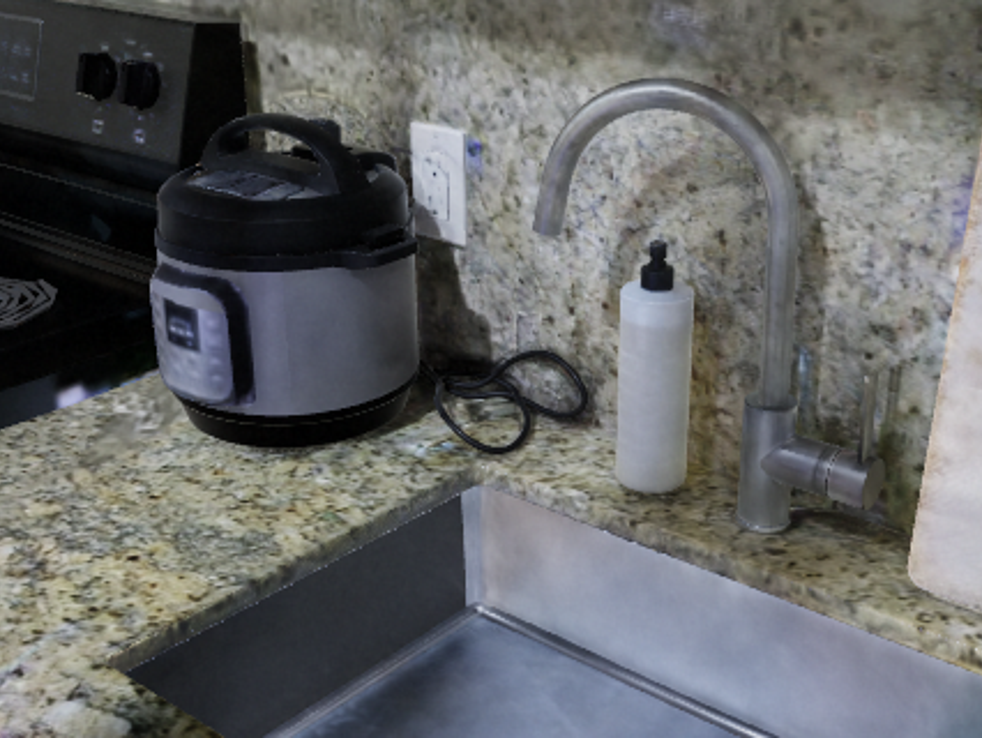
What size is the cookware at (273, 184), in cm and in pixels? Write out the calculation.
Physical span ≈ 21.6 cm
Edges: (163, 184), (405, 184)
Span in pixels = 405 − 163 = 242 px
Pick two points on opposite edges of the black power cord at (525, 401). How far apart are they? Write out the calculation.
Physical span ≈ 14.2 cm
Edges: (436, 407), (587, 397)
Span in pixels = √((587 − 436)² + (407 − 397)²) = 151 px
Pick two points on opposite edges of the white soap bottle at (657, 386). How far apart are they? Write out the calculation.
Physical span ≈ 6.0 cm
Edges: (618, 385), (688, 387)
Span in pixels = √((688 − 618)² + (387 − 385)²) = 70 px
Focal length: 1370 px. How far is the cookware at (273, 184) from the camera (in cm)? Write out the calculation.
Depth = focal length × physical span ÷ span in pixels = 1370 × 21.6 ÷ 242 = 122.3 cm
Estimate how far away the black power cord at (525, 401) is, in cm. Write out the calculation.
Depth = focal length × physical span ÷ span in pixels = 1370 × 14.2 ÷ 151 = 128.8 cm
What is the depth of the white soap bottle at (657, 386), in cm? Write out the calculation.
Depth = focal length × physical span ÷ span in pixels = 1370 × 6.0 ÷ 70 = 117.4 cm
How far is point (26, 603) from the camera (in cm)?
102.1
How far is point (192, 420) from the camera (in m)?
1.290
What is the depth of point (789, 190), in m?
1.030
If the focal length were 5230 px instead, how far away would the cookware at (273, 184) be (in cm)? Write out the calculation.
Depth = focal length × physical span ÷ span in pixels = 5230 × 21.6 ÷ 242 = 466.8 cm
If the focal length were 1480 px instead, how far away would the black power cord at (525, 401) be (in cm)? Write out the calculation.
Depth = focal length × physical span ÷ span in pixels = 1480 × 14.2 ÷ 151 = 139.2 cm
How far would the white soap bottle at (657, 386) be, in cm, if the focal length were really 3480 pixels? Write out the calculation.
Depth = focal length × physical span ÷ span in pixels = 3480 × 6.0 ÷ 70 = 298.3 cm
